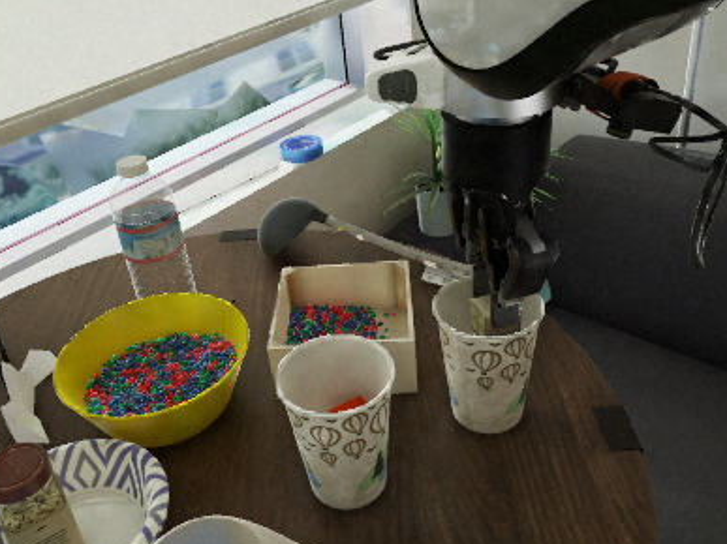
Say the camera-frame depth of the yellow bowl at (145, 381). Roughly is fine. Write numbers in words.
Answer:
twenty-seven inches
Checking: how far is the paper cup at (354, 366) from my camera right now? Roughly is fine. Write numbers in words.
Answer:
twenty-three inches
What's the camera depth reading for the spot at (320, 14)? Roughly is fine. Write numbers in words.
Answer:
sixty-one inches
